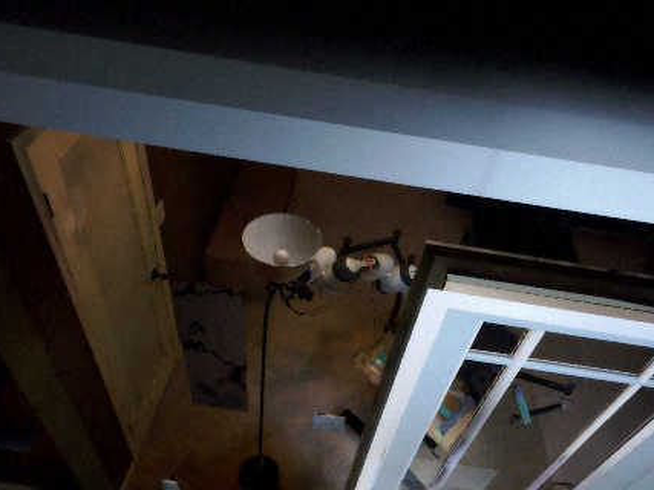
[request] depth from camera for pixel x=199, y=258
Answer in metres. Roughly is fine.
[reply] 3.4 m.
[request] Depth to the floor lamp near x=273, y=247, please. Answer in metres. Roughly is fine.
[reply] 1.7 m.
[request] What's the spatial distance between the floor lamp near x=273, y=247 and the door near x=115, y=228? Answer in metres. Roughly is fine.
[reply] 0.8 m.
[request] Is the separation between the door near x=115, y=228 and the camera under 4 m?
[reply] Yes.
[request] Please report the distance between the lens and pixel x=68, y=391. Answer in metres. Roughly is fine.
[reply] 1.9 m.
